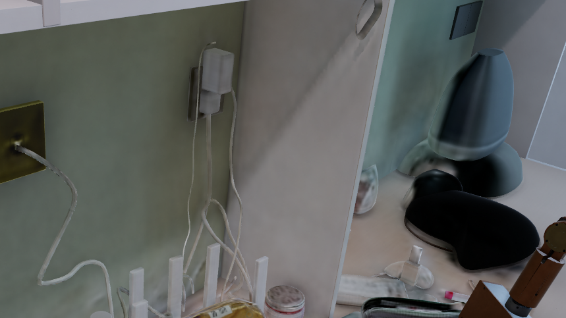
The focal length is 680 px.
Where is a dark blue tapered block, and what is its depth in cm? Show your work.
Location: (478, 118)
Edges: (457, 160), (499, 48)
Span in the image = √((499 - 457)² + (160 - 48)²) = 120 px
Real span ≈ 31.8 cm
Depth = focal length × real span / span in the image = 680 × 31.8 / 120 = 180.2 cm
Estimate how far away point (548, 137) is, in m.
2.514
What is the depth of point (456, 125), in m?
1.745
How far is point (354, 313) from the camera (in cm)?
128.8
